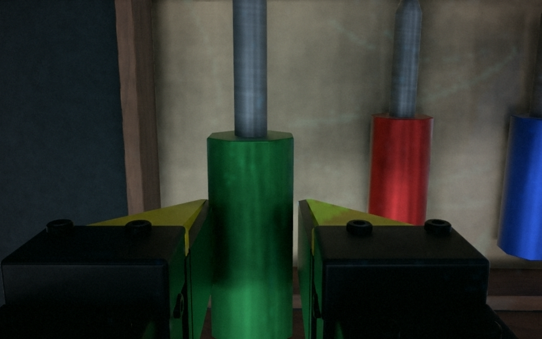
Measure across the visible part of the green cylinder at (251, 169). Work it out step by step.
Actual size ~ 1.8 cm
Opposite edges: (207, 169), (293, 169)
Size in the image = 293 - 207 = 86 px
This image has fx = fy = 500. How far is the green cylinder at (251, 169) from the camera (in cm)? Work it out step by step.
Distance = focal length * actual size / size in the image = 500 * 1.8 / 86 = 10.5 cm
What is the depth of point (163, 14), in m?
0.161
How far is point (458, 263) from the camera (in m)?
0.062
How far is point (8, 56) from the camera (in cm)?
16.9
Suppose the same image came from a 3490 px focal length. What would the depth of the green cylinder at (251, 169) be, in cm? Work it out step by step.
Distance = focal length * actual size / size in the image = 3490 * 1.8 / 86 = 73.0 cm
